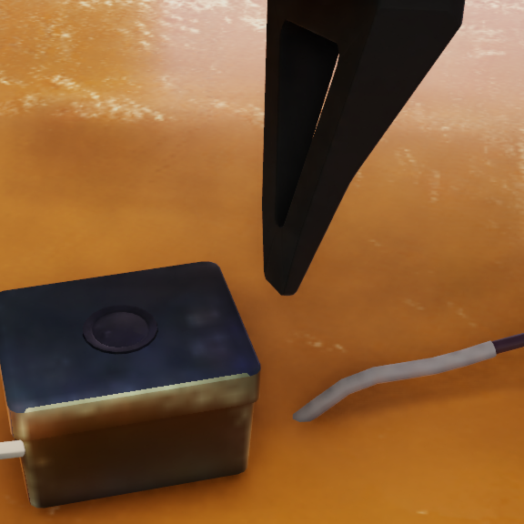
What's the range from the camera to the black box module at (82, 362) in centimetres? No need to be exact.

28cm

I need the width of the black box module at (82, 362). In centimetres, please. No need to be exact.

5cm

